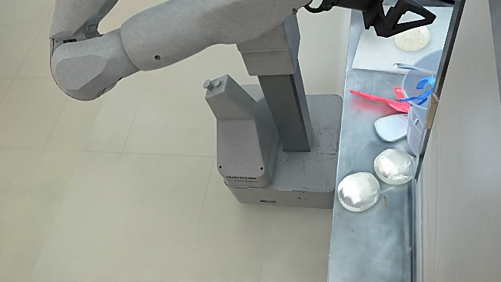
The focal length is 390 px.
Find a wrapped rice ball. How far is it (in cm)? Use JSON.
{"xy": [357, 191], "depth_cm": 90.4}
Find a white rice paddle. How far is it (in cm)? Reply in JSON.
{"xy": [396, 121], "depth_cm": 100.7}
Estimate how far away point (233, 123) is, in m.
1.629
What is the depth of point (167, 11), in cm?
66.4
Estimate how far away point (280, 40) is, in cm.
111.7
